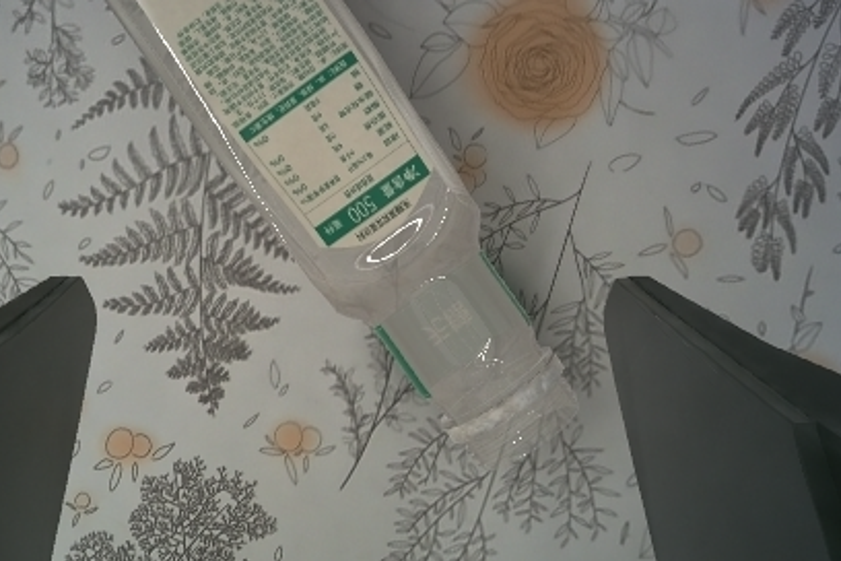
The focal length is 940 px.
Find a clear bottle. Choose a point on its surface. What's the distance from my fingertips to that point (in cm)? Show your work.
Where the fingertips would meet: pixel (348, 267), depth ≈ 14.8 cm
Clear bottle: pixel (481, 364), depth ≈ 27.4 cm
Ahead = object depth − fingertip depth = 27.4 − 14.8 = 12.6 cm
Right of the fingertips ≈ 3.9 cm
Down from the fingertips ≈ 2.4 cm
Distance = √(ahead² + right² + down²) = √(12.6² + 3.9² + 2.4²) = 13.4 cm
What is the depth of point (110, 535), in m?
0.331
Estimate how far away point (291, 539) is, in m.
0.326
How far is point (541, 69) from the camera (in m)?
0.317
